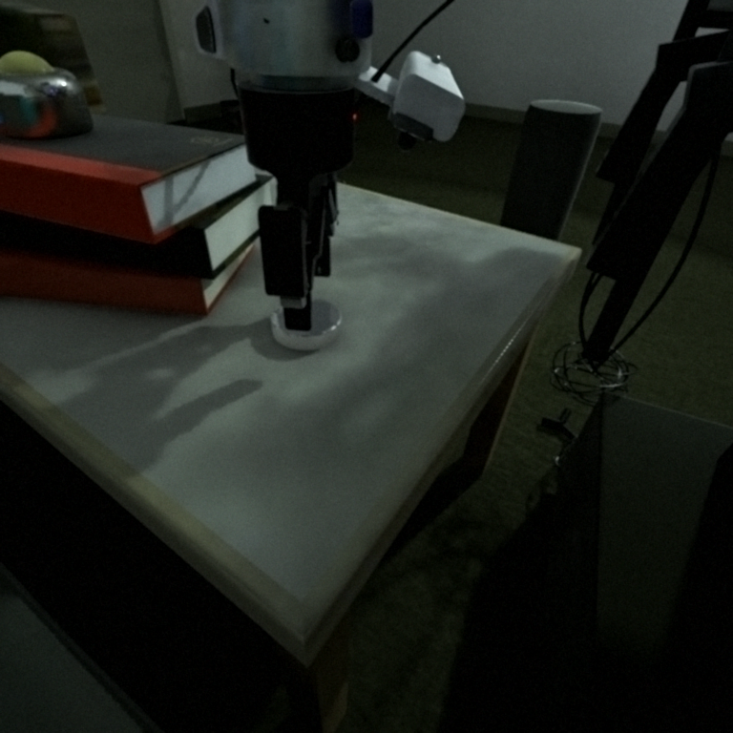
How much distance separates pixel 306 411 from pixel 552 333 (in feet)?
3.367

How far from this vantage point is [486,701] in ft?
1.799

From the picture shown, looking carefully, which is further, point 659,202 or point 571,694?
point 571,694

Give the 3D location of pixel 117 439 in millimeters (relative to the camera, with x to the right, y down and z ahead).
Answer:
(-169, 49, 294)

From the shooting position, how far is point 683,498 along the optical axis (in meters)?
0.512

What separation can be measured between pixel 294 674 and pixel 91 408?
0.273 metres

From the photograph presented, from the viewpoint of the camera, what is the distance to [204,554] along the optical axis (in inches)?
9.38

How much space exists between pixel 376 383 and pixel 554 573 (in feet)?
1.459

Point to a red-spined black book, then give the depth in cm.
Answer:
(127, 174), 31.7 cm

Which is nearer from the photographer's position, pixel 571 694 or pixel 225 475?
pixel 225 475

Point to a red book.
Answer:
[110, 287]

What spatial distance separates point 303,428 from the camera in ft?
1.012

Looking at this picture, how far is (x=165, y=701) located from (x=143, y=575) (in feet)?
0.573

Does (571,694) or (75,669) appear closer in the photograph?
(75,669)

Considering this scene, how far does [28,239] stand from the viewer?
0.401 metres

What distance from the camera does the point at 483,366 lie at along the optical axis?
369 mm

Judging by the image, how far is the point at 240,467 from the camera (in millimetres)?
281

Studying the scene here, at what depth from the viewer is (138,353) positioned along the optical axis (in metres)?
0.364

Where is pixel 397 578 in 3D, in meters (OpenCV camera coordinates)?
(0.047, 0.324, 0.661)
